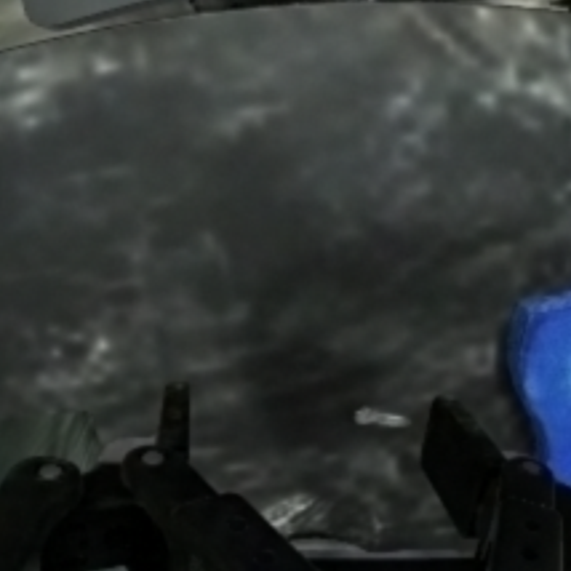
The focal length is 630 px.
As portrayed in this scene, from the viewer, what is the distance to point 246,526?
87mm

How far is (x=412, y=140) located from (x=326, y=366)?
11.4cm

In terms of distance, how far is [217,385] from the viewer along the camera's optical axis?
299 millimetres

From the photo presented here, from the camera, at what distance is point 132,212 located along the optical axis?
27.4 centimetres

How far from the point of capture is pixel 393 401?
30.8 centimetres

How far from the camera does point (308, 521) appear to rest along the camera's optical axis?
32.5 cm

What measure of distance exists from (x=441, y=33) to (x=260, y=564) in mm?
248

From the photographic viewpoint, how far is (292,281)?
28.8 centimetres

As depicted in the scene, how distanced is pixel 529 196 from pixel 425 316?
0.077 m

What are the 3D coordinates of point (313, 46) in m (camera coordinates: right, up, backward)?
(0.014, 0.103, -0.261)

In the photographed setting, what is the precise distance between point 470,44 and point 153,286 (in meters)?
0.182

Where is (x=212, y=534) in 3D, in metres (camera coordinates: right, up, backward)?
(-0.010, -0.035, -0.084)

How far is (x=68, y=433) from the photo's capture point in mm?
664

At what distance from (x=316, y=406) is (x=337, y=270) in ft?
0.227

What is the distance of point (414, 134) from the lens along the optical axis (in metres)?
0.274

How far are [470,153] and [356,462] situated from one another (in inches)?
6.49

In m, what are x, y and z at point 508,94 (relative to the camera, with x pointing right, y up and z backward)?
(0.102, 0.090, -0.271)

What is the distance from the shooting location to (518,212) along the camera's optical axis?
11.27 inches
